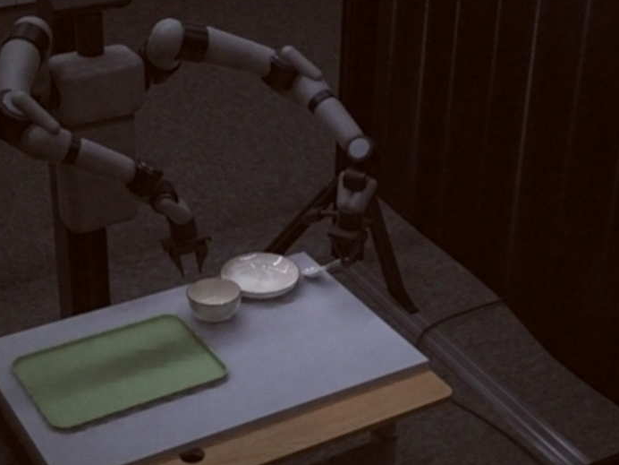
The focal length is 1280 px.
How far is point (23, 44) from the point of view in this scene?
2.555 metres

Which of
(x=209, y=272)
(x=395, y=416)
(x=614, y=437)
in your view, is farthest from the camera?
(x=209, y=272)

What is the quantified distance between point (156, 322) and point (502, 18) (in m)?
1.548

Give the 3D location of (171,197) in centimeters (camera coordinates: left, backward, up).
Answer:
(27.7, -255.9, 7.0)

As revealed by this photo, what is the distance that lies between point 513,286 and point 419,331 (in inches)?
13.09

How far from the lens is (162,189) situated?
8.377ft

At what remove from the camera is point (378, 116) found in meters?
4.469

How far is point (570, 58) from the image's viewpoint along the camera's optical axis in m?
3.427

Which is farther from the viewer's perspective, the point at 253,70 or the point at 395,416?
the point at 253,70

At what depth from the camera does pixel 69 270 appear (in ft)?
10.107

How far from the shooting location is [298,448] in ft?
7.908

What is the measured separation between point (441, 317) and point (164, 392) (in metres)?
1.552

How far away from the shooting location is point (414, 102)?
423.6cm

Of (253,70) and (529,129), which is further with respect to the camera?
(529,129)

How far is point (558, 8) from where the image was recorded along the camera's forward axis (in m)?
3.420

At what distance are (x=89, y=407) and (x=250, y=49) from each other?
0.861 metres

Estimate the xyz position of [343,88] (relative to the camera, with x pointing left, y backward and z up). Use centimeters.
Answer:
(-10.1, -385.5, 43.5)
